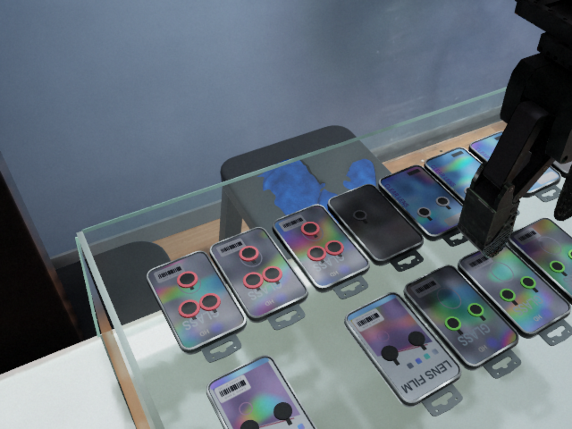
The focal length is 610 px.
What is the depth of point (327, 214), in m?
0.57
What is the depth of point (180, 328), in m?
0.48
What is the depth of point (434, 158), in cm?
63.8
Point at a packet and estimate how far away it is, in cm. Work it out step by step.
Location: (458, 330)
Endpoints: (425, 274), (509, 372)
Size in the image = √((509 - 425)² + (372 - 274)²) = 129 px
True size ≈ 10.6 cm
Depth = focal length × true size / size in the image = 610 × 10.6 / 129 = 50.1 cm
